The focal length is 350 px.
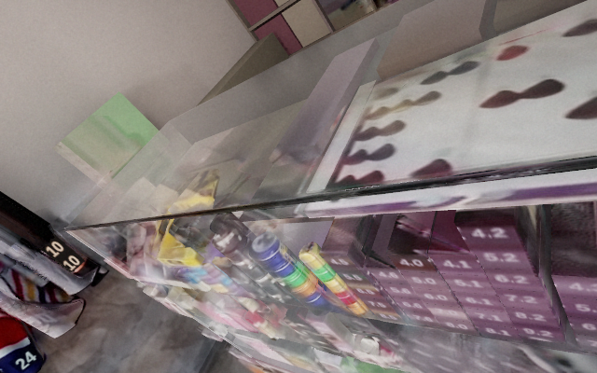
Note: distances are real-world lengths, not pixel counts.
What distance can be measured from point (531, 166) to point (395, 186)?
3.88 inches

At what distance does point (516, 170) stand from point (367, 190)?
0.117 meters

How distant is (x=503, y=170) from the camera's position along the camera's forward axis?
0.242 meters

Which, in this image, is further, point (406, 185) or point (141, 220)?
point (141, 220)

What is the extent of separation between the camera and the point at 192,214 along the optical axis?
52.4 centimetres

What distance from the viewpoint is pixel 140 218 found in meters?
0.661

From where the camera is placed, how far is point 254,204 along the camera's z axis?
42.6 cm

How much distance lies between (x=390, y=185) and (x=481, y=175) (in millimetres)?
74

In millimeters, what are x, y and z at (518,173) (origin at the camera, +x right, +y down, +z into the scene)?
(149, -9, 235)

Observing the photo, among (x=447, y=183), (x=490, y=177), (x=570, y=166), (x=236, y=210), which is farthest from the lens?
(x=236, y=210)

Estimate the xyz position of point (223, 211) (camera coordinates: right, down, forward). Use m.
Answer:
(-0.102, 0.033, 0.469)

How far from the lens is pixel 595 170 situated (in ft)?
0.782

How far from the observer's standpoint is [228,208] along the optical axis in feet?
1.518

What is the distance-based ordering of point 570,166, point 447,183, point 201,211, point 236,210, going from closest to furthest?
point 570,166
point 447,183
point 236,210
point 201,211

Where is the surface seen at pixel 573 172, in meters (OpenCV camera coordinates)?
(0.195, -0.010, 0.246)

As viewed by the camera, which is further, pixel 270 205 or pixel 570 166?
pixel 270 205

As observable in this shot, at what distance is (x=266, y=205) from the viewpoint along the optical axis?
1.342 ft

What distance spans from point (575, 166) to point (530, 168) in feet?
0.077

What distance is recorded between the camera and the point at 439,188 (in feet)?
1.017

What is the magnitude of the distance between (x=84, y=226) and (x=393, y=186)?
34.79 inches

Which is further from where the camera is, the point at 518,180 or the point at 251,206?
the point at 251,206

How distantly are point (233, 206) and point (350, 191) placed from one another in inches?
7.34

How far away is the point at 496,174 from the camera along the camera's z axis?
243 millimetres
